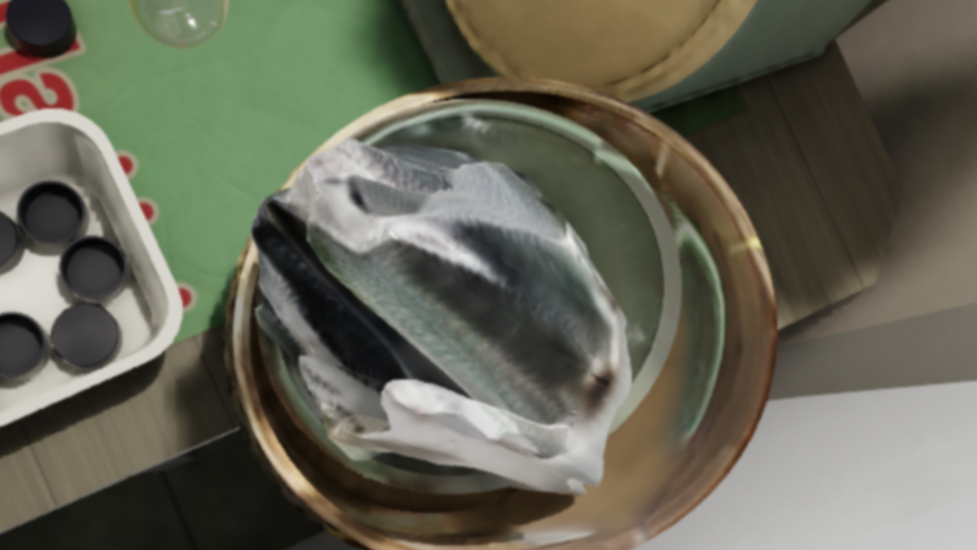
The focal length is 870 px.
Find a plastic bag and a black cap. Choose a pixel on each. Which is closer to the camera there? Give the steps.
Plastic bag: pixel (465, 330), depth ≈ 32.3 cm
Black cap: pixel (37, 28), depth ≈ 55.5 cm
Comparison: 32.3 < 55.5
Closer to the camera: plastic bag
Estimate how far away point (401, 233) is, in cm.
29.4
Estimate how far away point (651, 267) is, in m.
0.461
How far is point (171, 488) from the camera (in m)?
1.247
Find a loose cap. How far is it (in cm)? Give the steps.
Location: (98, 343)
Edge pixels: (61, 311), (111, 360)
Size in pixels = sqrt((111 - 61)^2 + (360 - 311)^2) = 70 px
True size ≈ 4.2 cm
Distance = focal length * true size / size in pixels = 870 * 4.2 / 70 = 52.2 cm
